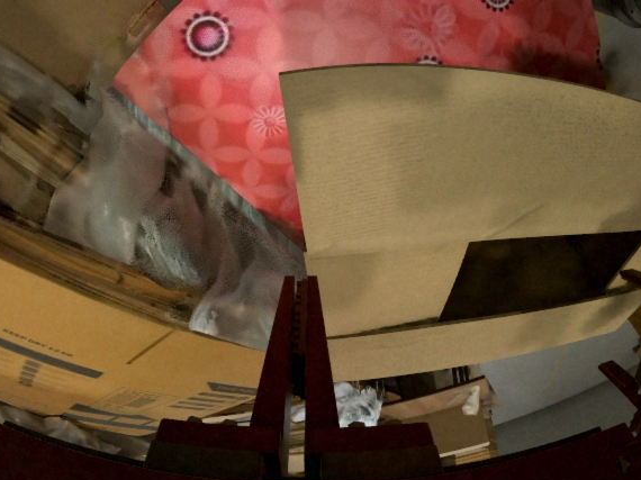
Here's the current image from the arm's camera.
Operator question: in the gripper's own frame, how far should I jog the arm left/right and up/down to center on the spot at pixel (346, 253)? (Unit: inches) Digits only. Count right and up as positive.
1.1, -0.9
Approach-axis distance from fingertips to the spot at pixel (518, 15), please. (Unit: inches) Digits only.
11.0
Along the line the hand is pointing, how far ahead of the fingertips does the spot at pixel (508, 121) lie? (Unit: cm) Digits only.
4.5
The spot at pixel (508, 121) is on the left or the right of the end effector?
right
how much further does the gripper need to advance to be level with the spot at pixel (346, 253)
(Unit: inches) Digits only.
3.5
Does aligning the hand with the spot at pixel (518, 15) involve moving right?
yep
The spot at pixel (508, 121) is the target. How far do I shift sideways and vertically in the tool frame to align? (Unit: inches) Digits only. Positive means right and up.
4.1, 3.0
